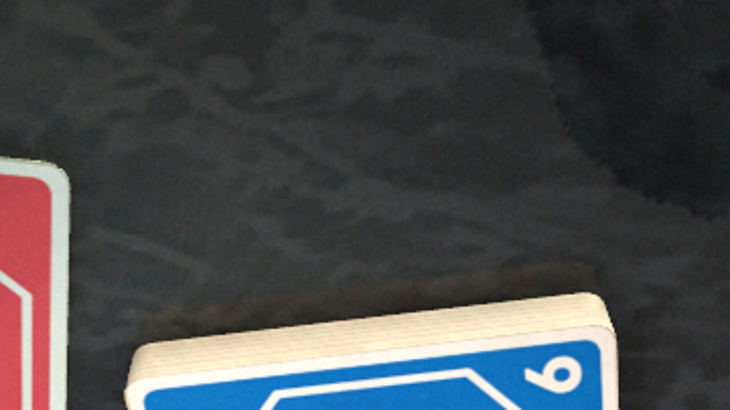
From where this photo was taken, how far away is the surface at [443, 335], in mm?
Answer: ~218 millimeters
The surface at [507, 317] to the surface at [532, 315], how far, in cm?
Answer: ~0.4 centimeters
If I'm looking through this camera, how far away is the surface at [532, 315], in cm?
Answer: ~22.0 centimeters
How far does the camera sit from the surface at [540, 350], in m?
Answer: ~0.218 meters
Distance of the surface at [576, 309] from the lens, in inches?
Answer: ~8.7 inches
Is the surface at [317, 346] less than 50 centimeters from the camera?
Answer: yep
